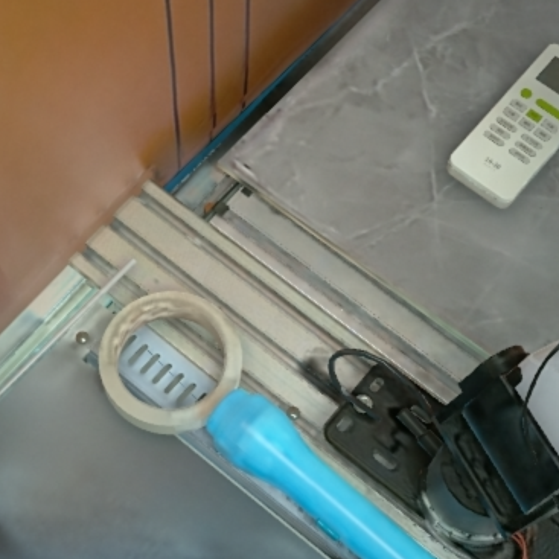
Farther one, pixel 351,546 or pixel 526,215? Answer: pixel 526,215
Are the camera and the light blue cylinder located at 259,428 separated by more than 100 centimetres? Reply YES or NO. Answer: NO
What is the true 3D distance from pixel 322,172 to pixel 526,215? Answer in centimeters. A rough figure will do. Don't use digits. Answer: fifteen centimetres
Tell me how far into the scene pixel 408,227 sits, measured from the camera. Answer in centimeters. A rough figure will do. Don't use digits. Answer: eighty-six centimetres
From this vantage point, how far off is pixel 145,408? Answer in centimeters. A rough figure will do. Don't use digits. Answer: seventy-seven centimetres
